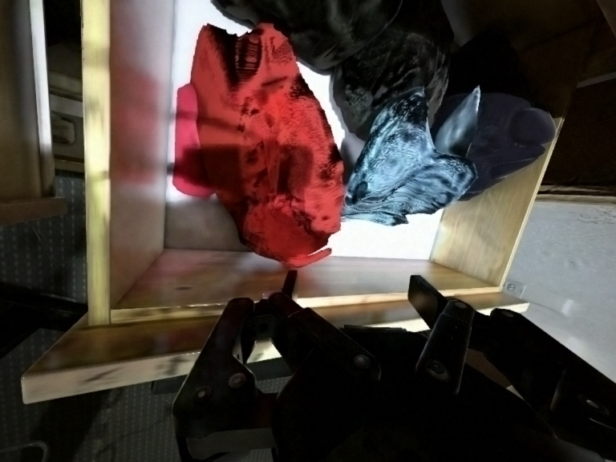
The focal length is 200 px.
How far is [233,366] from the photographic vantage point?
0.07 m

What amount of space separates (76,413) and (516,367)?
1367 mm

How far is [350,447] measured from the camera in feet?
0.12

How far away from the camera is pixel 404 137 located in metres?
0.23

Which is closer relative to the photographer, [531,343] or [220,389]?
[220,389]

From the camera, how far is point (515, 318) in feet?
0.31

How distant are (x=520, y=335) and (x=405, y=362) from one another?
60 mm

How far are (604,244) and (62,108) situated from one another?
5.318 feet

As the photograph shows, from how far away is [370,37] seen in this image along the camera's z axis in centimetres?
21.7

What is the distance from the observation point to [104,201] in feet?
0.42

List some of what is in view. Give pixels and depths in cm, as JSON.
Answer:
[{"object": "pinkish-red cloth", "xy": [191, 165], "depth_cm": 25.3}, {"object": "red cloth", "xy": [256, 126], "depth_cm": 22.2}, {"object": "light blue cloth", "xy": [407, 187], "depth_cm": 28.9}]

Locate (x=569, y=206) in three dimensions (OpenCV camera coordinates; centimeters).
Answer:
(109.0, -10.2, 81.6)

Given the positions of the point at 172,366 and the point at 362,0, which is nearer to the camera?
the point at 172,366

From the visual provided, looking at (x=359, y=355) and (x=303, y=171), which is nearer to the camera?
(x=359, y=355)

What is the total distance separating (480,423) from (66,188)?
0.99 m

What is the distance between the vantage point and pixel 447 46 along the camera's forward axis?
262 millimetres

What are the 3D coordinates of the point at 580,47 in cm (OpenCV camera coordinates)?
(44.0, -29.6, 31.7)

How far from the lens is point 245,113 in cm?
21.8
